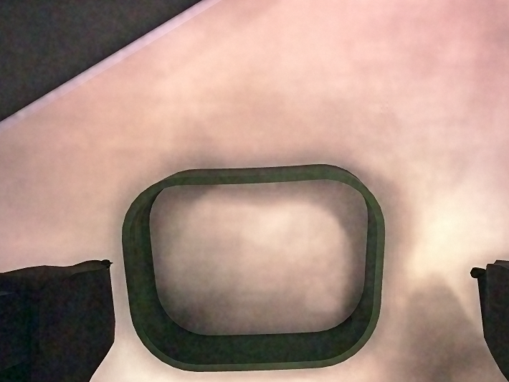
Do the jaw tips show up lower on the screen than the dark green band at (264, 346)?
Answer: No.
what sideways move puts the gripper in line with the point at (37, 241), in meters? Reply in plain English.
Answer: The lateral move that lines the hand up with the point at (37, 241) is 0.05 meters left.
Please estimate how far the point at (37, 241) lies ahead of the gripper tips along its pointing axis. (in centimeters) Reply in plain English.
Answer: For the fingertips to be even with the point at (37, 241), the arm must advance 2 centimeters.
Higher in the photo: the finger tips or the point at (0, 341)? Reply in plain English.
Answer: In the photo, the finger tips appear higher than the point at (0, 341).
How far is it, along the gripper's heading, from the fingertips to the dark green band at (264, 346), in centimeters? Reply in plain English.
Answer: The approach depth from the fingertips to the dark green band at (264, 346) is about 1 centimeter.
